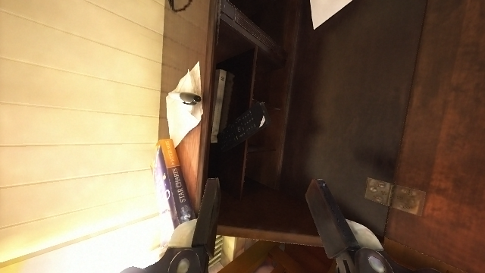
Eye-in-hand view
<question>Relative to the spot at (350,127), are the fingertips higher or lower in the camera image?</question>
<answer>Lower.</answer>
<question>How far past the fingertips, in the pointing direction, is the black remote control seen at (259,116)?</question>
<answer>17.3 centimeters.</answer>
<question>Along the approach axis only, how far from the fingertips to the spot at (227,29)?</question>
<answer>26.7 centimeters.</answer>
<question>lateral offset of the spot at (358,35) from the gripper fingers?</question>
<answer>22.3 centimeters to the right.</answer>
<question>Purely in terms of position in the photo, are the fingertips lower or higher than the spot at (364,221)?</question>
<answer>Higher.</answer>
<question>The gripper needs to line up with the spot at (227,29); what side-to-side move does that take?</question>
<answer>4.2 centimeters to the left.</answer>
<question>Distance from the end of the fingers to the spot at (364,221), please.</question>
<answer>31.8 centimeters.</answer>
